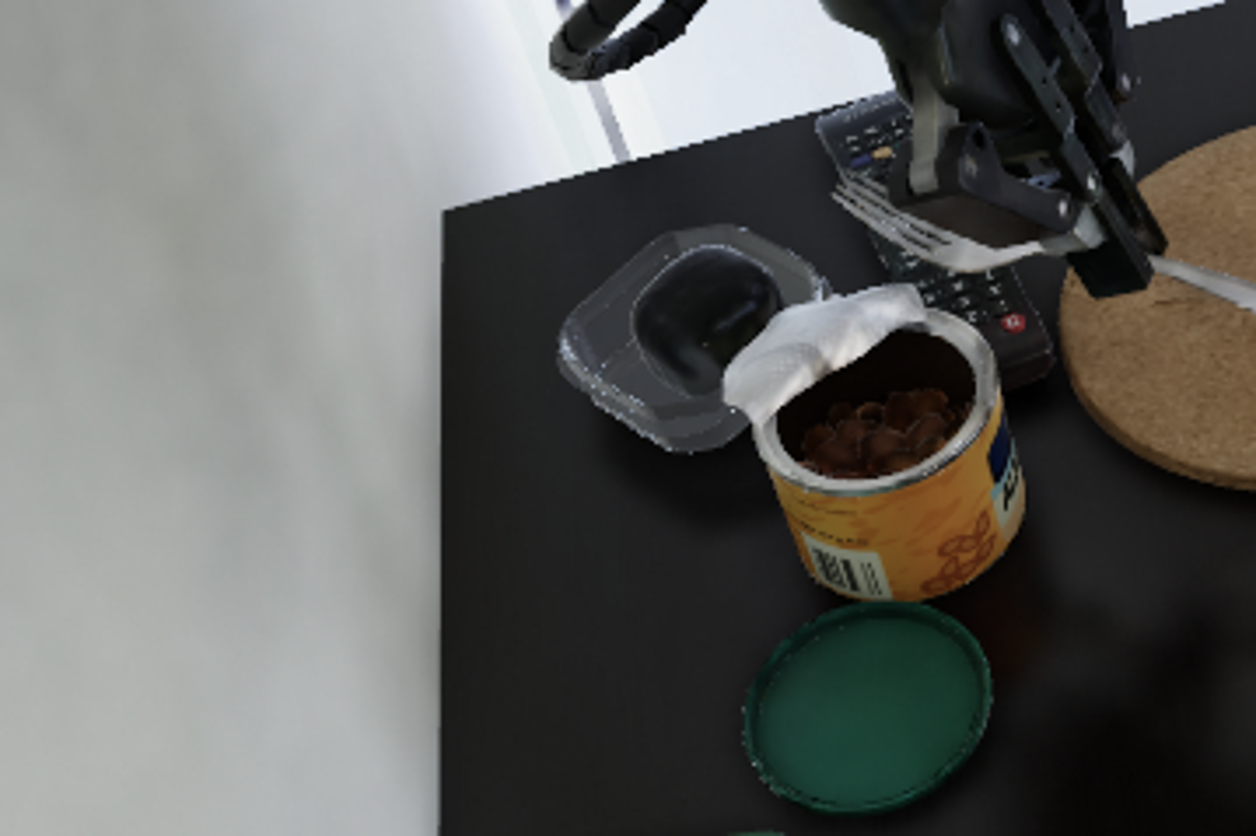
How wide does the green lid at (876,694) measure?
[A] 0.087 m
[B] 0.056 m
A
